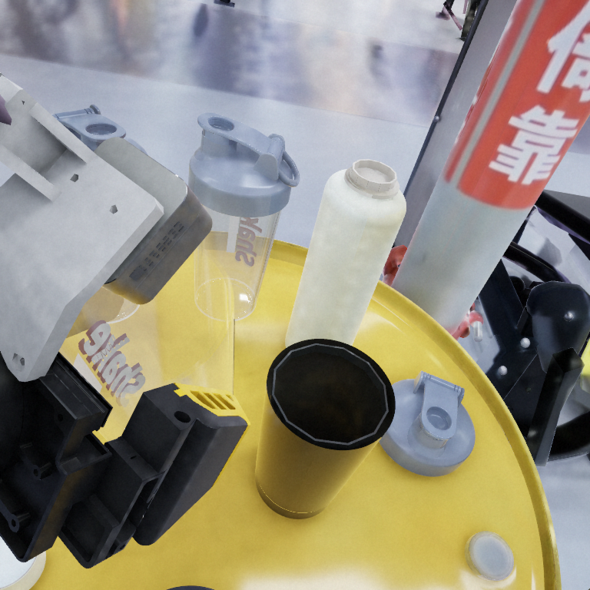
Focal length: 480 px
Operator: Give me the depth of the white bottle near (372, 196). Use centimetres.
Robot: 36.1 cm
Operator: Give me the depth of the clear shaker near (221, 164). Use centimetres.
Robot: 40.3 cm
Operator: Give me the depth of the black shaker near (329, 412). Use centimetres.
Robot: 40.0 cm
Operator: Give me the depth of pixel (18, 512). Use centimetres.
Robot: 15.7 cm
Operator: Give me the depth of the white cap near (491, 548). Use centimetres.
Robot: 38.5 cm
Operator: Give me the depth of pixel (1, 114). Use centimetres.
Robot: 13.0 cm
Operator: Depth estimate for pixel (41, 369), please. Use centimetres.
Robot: 14.6 cm
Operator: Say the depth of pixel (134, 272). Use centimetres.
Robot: 14.8 cm
